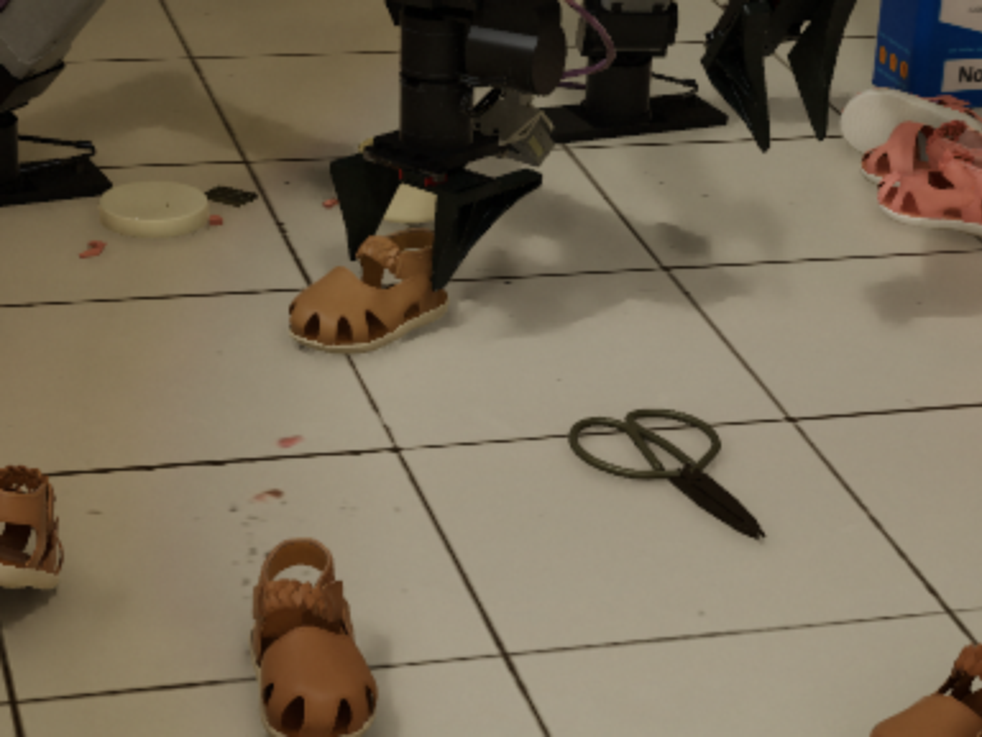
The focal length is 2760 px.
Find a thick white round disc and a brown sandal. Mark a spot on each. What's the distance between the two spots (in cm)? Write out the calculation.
Thick white round disc: at (185, 208), depth ≈ 234.5 cm
Brown sandal: at (343, 326), depth ≈ 214.8 cm
Gap across the image ≈ 18.8 cm
Depth gap = 234.5 - 214.8 = 19.7 cm
Distance = √(gap across the image² + depth gap²) = √(18.8² + 19.7²) = 27.2 cm
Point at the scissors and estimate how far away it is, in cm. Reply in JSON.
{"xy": [742, 520], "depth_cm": 190.2}
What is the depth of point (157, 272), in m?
2.256
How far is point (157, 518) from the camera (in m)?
1.864
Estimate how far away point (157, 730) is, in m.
1.620
